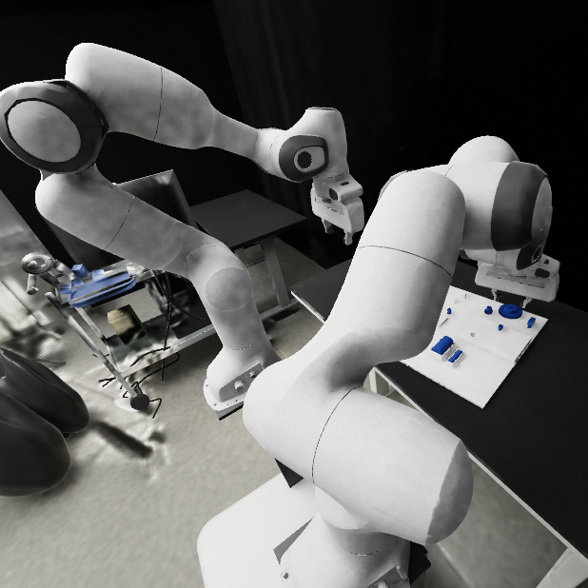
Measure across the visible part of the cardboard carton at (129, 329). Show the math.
Physical size: about 24.1 cm
Edge pixels: (116, 309), (138, 342)
Size in the image = sqrt((138 - 116)^2 + (342 - 309)^2) = 40 px
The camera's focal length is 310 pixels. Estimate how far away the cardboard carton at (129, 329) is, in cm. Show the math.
Distance = focal length * physical size / size in the image = 310 * 24.1 / 40 = 186.8 cm
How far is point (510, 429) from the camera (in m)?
0.656
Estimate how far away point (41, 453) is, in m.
1.379
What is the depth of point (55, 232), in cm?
140.4
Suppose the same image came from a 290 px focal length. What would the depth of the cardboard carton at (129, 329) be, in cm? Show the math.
Distance = focal length * physical size / size in the image = 290 * 24.1 / 40 = 174.7 cm
